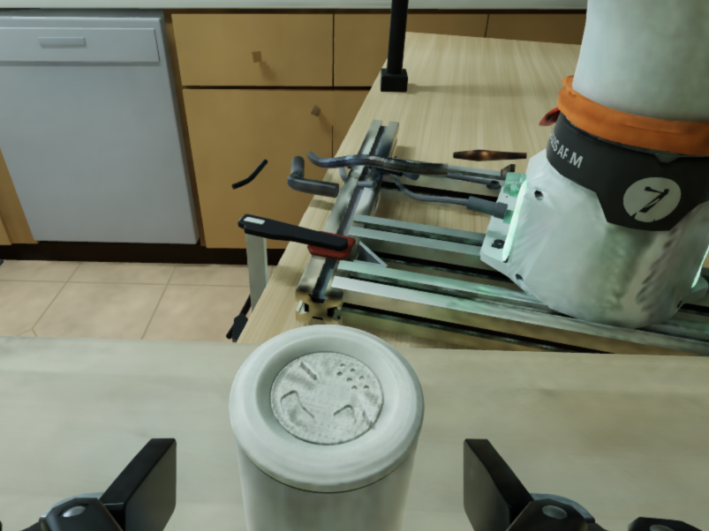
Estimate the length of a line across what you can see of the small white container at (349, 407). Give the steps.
Actual span: about 4.3 cm
Opposite edges: (235, 442), (417, 442)
Span in the image = 417 - 235 = 182 px
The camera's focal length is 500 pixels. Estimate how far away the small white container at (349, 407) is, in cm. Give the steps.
Depth = focal length * actual span / span in the image = 500 * 4.3 / 182 = 11.8 cm
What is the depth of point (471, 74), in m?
1.05
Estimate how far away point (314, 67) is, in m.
1.46
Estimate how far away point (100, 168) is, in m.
1.64
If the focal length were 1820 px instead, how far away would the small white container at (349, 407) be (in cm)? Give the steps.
Depth = focal length * actual span / span in the image = 1820 * 4.3 / 182 = 43.0 cm
